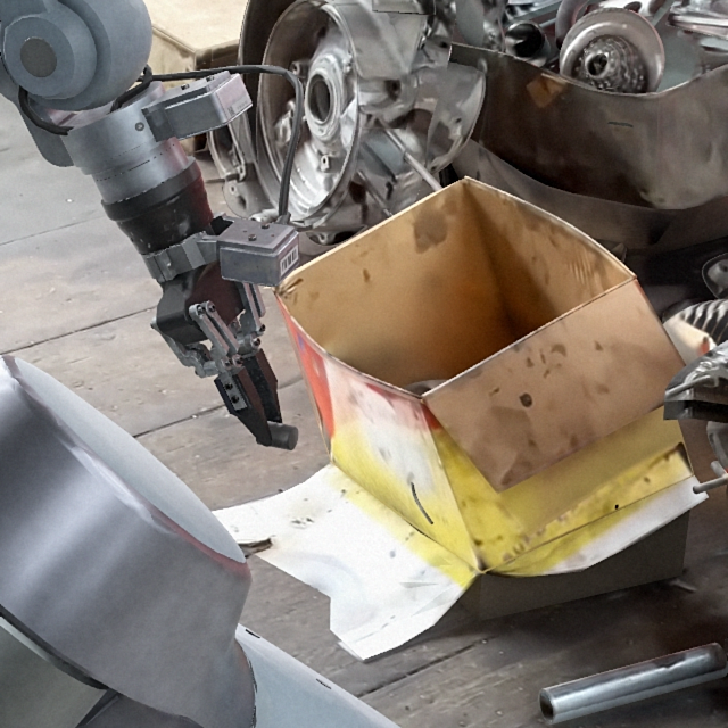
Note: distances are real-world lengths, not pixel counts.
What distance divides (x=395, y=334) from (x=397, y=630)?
0.266 meters

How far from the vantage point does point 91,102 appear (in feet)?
5.089

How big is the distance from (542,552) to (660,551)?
0.354 ft

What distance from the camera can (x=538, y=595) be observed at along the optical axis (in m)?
1.780

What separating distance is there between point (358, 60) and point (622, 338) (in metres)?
0.461

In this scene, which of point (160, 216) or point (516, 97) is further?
point (516, 97)

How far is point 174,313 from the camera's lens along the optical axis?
158.2 cm

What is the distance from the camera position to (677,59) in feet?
7.204

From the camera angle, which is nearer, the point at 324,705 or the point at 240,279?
the point at 324,705

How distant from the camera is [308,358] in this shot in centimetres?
183.2

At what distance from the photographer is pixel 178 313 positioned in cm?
158.0

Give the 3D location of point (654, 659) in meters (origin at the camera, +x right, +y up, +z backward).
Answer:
(0.203, -0.206, -1.690)

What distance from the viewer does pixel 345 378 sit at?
175.0 cm

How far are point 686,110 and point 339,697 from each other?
4.534 ft

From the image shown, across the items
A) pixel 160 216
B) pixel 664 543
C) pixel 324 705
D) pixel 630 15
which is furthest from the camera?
pixel 630 15

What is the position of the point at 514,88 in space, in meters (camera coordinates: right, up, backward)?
(0.133, 0.244, -2.140)

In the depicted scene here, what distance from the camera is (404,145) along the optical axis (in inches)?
81.69
